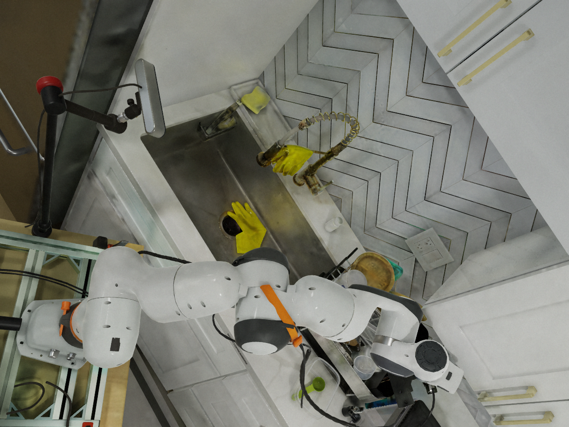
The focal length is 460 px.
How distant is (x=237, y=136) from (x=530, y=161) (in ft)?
3.550

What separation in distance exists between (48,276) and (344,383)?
93.3 cm

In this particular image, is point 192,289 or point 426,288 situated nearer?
point 192,289

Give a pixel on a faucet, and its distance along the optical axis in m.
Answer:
(310,171), 1.612 m

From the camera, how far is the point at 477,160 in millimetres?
1308

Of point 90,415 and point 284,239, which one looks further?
point 284,239

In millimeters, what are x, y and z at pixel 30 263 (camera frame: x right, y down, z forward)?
(-687, 135, 1259)

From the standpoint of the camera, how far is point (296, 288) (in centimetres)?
91.8

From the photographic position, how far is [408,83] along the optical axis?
53.49 inches

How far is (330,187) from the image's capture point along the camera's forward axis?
5.660 feet

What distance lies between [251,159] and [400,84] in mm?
615

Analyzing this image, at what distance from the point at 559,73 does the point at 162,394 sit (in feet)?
6.253

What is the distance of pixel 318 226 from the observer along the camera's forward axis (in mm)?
1657

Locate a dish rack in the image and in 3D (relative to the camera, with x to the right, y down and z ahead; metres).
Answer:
(355, 383), at (0.208, 0.496, 1.361)

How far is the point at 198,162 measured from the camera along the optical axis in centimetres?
177.9

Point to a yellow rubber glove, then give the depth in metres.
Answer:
(249, 229), 1.779 metres

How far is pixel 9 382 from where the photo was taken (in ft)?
3.715

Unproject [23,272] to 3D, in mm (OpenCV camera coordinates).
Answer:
(-689, 157, 1226)

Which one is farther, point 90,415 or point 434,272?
point 434,272

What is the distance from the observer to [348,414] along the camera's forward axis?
1386mm
